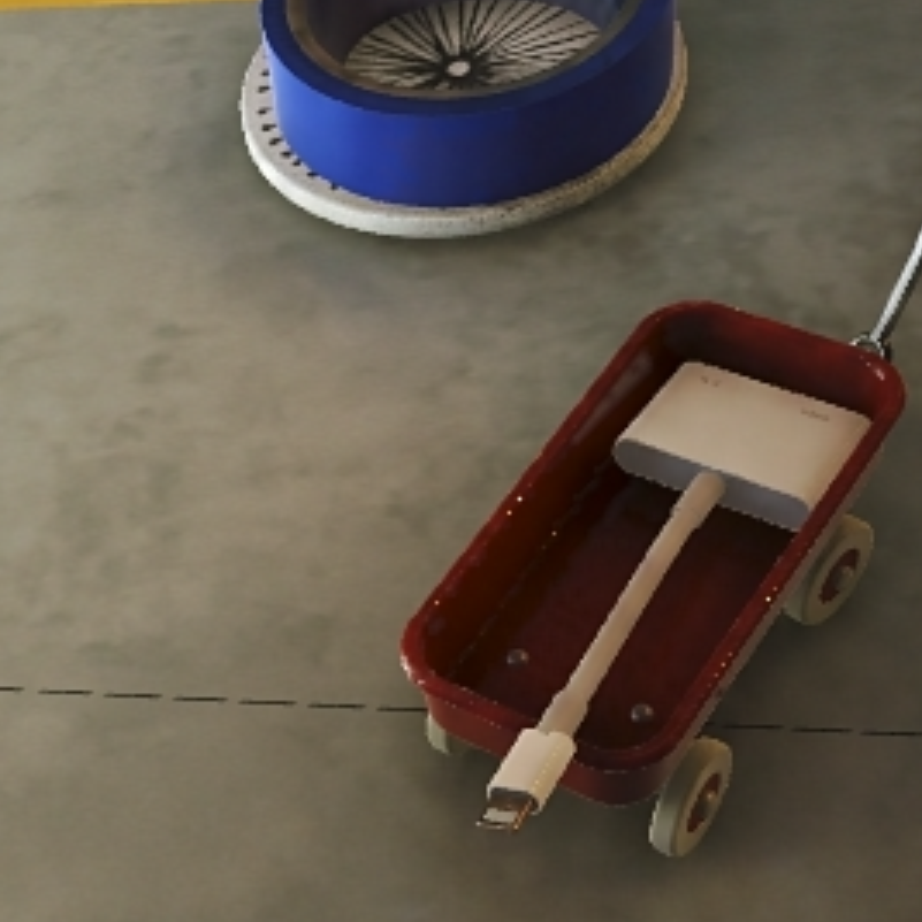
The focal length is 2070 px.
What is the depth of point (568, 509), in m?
0.37
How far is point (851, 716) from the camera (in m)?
0.37
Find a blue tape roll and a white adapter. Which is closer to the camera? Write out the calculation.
Blue tape roll: at (585, 108), depth ≈ 44.1 cm
White adapter: at (709, 457), depth ≈ 35.9 cm
Comparison: 35.9 < 44.1
Closer: white adapter
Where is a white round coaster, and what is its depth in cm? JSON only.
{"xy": [295, 184], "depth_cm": 47.4}
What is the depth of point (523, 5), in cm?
49.8
